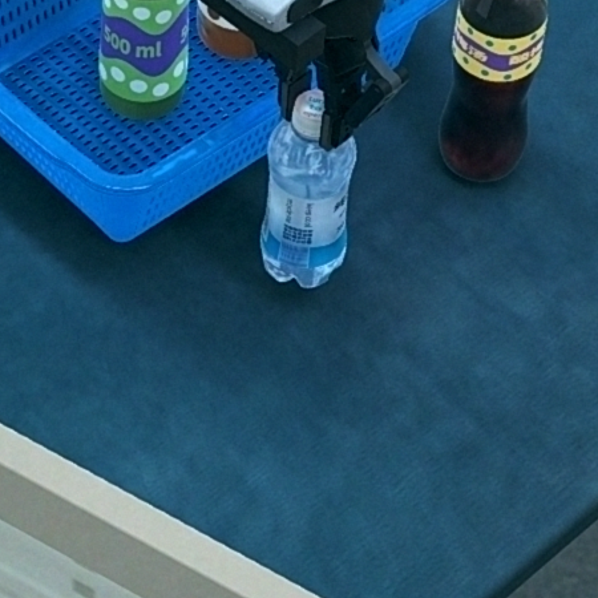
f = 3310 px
the point at (368,210) z-depth - 2.41 m.
depth at the cola bottle at pixel (491,77) - 2.34 m.
depth of the blue basket at pixel (7,116) - 2.32 m.
